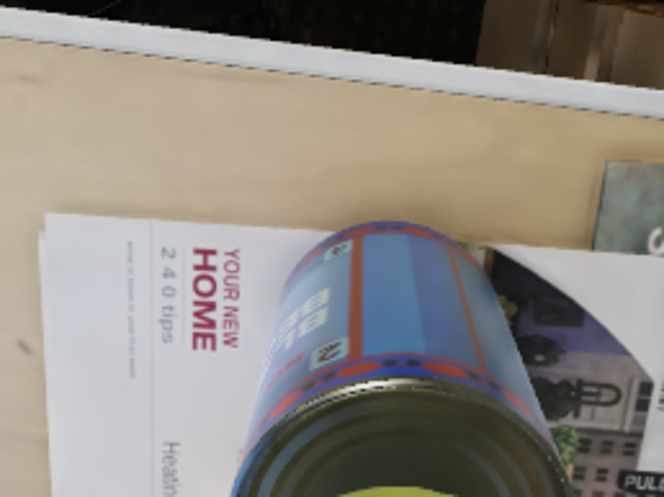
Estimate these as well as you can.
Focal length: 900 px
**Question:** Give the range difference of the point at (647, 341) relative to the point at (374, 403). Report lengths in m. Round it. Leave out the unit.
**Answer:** 0.11

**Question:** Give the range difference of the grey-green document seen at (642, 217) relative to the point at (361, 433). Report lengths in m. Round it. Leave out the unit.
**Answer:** 0.10

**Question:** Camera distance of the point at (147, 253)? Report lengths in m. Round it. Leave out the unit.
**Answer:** 0.29

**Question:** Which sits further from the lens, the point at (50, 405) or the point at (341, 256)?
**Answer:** point at (50, 405)

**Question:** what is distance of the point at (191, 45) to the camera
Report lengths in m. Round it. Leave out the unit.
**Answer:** 0.27

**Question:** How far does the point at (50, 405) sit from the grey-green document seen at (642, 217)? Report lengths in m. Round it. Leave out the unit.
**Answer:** 0.20

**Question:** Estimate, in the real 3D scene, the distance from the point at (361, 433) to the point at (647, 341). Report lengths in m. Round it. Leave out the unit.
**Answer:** 0.15

